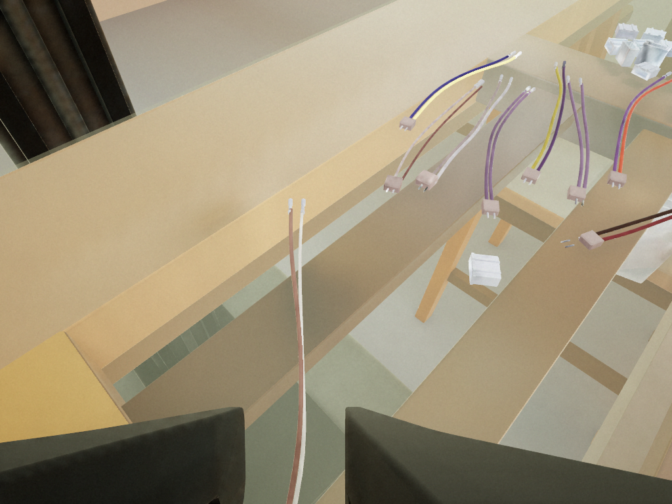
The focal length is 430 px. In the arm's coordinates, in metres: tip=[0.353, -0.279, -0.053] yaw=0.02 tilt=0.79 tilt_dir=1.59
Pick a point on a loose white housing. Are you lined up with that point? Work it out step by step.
Loose white housing: pixel (628, 55)
Spot straight below the gripper: (306, 493)
Gap right in the image ≈ 0.153 m
Gap up in the image ≈ 0.194 m
Image right, in the arm's axes = (cos(yaw), sin(yaw)) = (cos(0.02), sin(0.02)) = (1.000, 0.020)
Image up, in the arm's axes = (-sin(yaw), cos(yaw)) = (-0.020, 1.000)
Move = gap right × image right + gap up × image up = 0.153 × (1.000, 0.020) + 0.194 × (-0.020, 1.000) = (0.149, 0.197) m
New position = tip + move = (0.353, -0.279) + (0.149, 0.197) = (0.502, -0.082) m
Distance to move = √(0.149² + 0.197²) = 0.247 m
Lined up (within 0.02 m)? 0.247 ≥ 0.02, so no
